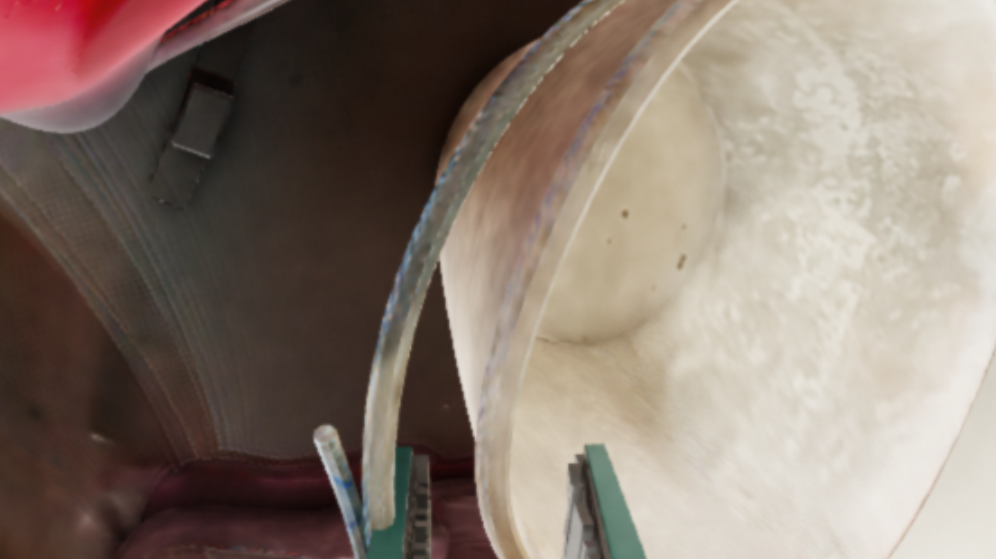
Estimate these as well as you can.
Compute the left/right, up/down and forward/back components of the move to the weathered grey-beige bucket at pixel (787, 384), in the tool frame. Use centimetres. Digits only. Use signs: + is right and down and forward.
[14.6, 7.2, 13.5]
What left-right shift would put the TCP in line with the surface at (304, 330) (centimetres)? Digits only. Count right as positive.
-7.6
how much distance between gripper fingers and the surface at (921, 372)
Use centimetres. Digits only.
23.1
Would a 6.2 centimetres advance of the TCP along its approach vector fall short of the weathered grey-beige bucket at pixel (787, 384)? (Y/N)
Y
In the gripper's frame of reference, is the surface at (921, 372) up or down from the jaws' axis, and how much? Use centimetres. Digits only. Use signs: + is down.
5.0
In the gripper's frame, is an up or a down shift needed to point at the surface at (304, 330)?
down
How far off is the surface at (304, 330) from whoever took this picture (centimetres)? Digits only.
28.8
